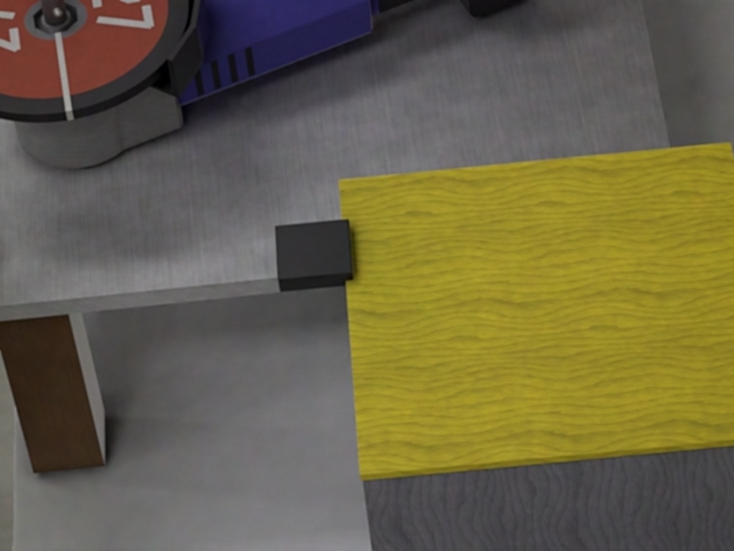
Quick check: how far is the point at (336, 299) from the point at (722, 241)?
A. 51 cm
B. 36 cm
B. 36 cm

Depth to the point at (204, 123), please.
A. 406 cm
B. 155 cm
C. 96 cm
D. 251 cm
B. 155 cm

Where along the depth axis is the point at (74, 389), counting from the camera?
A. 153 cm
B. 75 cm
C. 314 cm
A. 153 cm

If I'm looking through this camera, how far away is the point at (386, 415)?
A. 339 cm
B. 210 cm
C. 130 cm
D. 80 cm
C. 130 cm

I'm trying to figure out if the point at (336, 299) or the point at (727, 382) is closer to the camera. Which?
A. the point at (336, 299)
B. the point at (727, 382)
B. the point at (727, 382)

